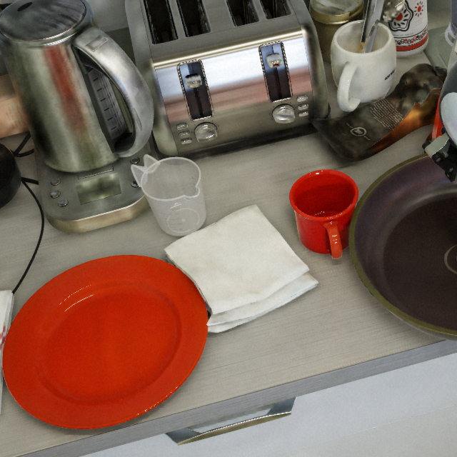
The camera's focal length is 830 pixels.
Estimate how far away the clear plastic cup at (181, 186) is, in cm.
113.1
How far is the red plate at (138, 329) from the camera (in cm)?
98.9
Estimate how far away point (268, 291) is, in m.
1.066
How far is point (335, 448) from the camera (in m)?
1.221
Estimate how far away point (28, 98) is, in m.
1.135
